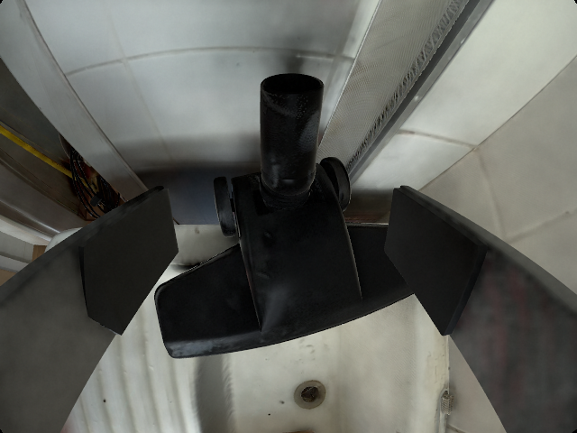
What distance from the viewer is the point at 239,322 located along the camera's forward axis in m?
0.178

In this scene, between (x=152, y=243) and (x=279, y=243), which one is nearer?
(x=152, y=243)

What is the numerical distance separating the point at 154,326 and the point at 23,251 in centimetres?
136.8

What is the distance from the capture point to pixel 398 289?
207 millimetres

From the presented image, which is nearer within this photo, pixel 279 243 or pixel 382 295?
pixel 279 243

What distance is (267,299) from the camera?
0.573 feet

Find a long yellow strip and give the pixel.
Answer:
(63, 170)

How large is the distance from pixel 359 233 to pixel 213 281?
0.131m

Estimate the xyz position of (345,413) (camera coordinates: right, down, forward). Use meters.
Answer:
(0.112, 0.386, 0.367)

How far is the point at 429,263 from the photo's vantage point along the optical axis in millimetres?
64

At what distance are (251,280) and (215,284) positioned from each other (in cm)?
3.1

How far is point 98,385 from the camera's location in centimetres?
17.8

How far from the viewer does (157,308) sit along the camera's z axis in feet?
0.558

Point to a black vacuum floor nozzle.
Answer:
(331, 271)

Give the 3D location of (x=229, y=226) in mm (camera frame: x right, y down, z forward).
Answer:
(-48, 8, 196)

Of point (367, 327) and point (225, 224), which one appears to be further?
point (367, 327)

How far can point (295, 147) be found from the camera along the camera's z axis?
0.140 meters

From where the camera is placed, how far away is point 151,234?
76mm
